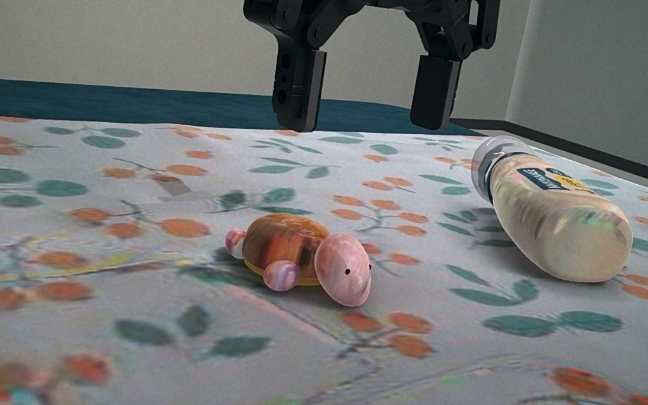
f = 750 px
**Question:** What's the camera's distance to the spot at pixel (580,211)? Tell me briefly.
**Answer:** 40.1 centimeters.

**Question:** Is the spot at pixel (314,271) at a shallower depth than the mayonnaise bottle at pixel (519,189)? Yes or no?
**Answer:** yes

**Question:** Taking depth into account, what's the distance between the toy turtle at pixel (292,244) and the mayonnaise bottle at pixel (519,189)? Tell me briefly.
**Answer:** 16.0 centimeters

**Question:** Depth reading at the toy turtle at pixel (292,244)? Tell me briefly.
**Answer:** Its depth is about 34.3 centimeters.

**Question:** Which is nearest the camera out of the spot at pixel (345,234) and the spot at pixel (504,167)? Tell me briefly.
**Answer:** Pretty sure it's the spot at pixel (345,234).

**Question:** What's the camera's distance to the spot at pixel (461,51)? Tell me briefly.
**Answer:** Its depth is about 39.0 centimeters.

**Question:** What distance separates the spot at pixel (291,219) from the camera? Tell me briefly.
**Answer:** That's 35.8 centimeters.

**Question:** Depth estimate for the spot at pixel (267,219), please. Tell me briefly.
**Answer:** Around 36.3 centimeters.

